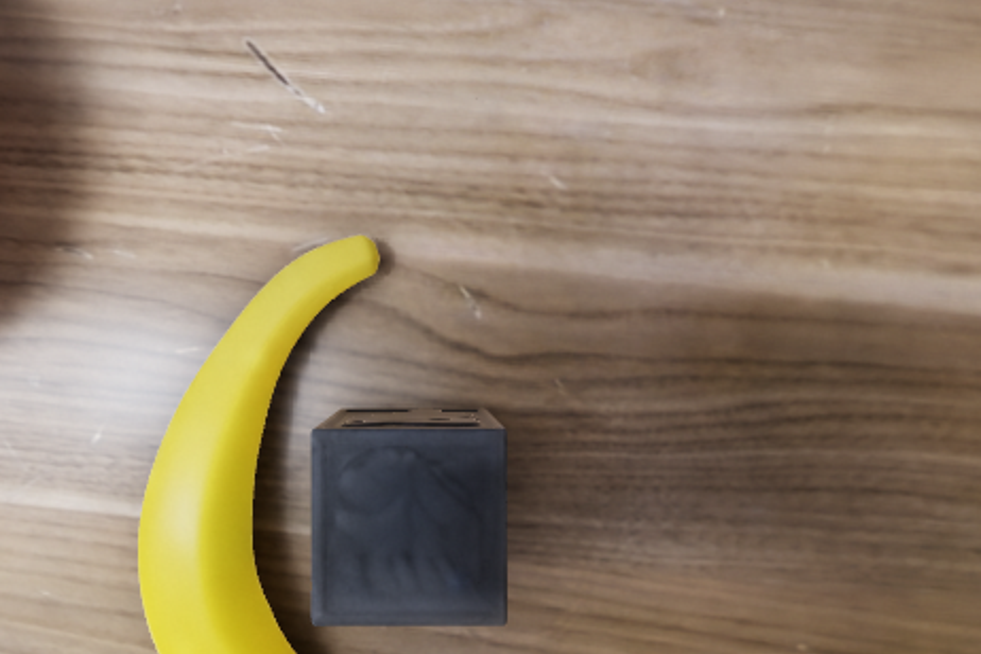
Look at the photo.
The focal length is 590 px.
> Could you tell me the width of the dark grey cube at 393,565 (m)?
0.054 m
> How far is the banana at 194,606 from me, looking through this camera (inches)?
7.3 in
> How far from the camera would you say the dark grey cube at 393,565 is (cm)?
16.3 cm
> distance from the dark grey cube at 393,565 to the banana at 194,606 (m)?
0.070 m
